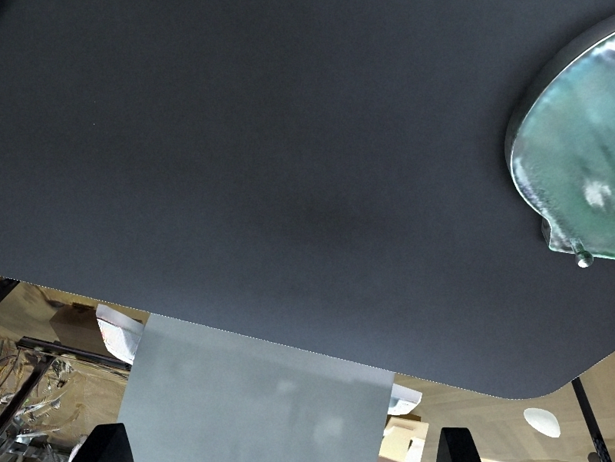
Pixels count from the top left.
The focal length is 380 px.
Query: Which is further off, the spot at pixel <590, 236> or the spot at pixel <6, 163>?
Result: the spot at pixel <6, 163>
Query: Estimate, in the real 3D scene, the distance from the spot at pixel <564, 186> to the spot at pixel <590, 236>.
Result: around 5.3 cm
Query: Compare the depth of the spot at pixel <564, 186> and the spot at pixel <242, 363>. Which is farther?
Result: the spot at pixel <242, 363>
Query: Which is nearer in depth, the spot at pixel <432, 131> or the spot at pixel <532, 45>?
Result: the spot at pixel <532, 45>
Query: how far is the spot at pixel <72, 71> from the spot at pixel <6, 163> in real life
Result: around 12.9 cm
